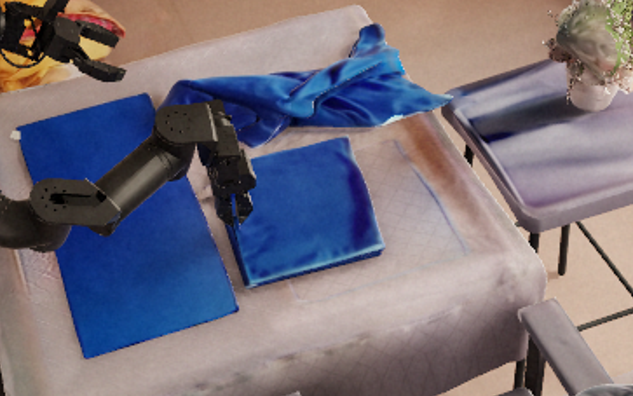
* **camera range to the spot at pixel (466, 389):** 296 cm.
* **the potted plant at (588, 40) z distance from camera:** 242 cm.
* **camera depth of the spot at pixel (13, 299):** 227 cm.
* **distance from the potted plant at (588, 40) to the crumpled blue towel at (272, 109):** 65 cm.
